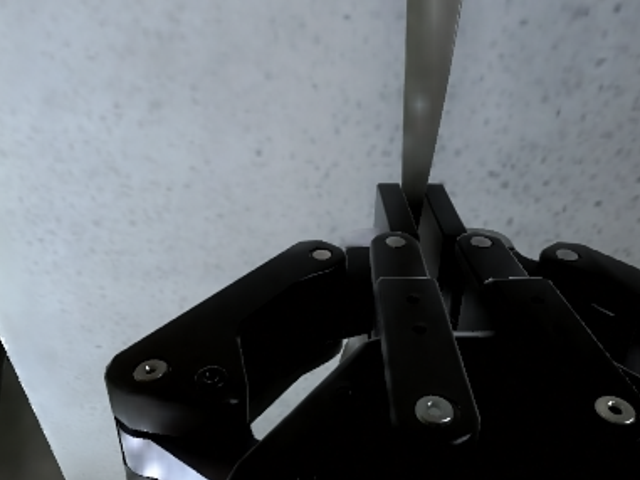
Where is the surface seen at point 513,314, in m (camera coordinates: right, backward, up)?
(0.034, -0.095, -0.013)

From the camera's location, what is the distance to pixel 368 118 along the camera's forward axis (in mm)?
227

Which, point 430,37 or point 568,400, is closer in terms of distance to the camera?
point 568,400

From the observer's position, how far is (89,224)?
25.7 cm

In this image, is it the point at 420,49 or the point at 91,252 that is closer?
the point at 420,49

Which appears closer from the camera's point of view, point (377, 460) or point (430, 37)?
point (377, 460)

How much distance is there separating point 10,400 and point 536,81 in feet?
2.867

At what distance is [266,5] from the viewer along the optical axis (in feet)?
0.663

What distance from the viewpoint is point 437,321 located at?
0.303ft

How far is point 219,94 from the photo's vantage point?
22.2cm

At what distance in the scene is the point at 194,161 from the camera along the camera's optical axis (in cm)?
23.9

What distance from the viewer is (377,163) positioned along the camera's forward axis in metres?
0.239

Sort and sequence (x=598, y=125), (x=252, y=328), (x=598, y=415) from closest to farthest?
1. (x=598, y=415)
2. (x=252, y=328)
3. (x=598, y=125)

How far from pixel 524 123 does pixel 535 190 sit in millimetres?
35

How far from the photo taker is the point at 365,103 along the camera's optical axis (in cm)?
22.3

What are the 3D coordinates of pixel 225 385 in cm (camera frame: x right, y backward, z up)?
(-1.5, -8.4, -2.3)

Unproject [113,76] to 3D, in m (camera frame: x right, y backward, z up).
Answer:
(-0.083, -0.217, 0.066)

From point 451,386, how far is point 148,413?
0.046m

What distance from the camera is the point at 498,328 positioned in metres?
0.105

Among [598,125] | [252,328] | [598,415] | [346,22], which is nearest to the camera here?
[598,415]

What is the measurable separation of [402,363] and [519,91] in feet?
0.569

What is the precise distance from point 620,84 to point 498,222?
3.01 inches

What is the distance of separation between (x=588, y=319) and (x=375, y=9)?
136 mm
